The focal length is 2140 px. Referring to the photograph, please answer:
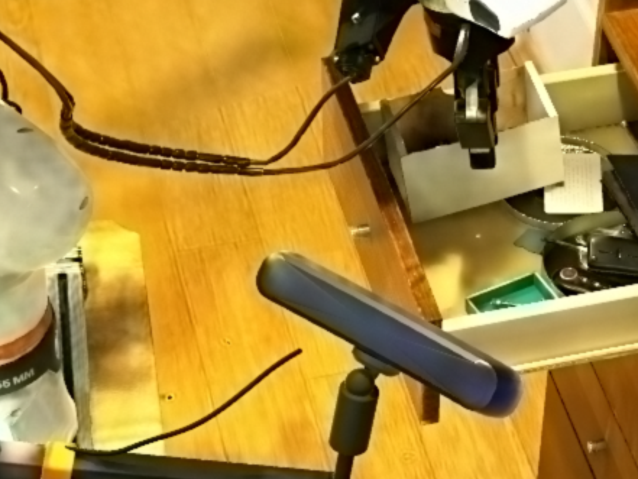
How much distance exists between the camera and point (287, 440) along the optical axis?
10.054ft

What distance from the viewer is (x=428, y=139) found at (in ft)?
6.549

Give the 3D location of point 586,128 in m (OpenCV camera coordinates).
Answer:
(0.256, -0.106, 2.038)

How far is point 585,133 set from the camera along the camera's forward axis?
2.038 m

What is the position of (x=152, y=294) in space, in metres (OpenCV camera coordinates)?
(-0.251, 0.083, 3.278)

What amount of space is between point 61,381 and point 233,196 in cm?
146.9

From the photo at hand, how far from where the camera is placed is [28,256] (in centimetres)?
172.6

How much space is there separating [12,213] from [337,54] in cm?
28.6

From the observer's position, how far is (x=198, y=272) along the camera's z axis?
10.864 ft

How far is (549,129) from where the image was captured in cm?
190.9

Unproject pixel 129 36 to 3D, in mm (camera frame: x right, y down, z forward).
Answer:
(-328, -351, 3733)

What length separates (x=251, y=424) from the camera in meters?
3.087

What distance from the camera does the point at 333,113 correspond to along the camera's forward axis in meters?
1.935

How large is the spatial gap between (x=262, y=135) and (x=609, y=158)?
165.0 cm

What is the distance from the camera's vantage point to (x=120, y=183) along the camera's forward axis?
3461mm
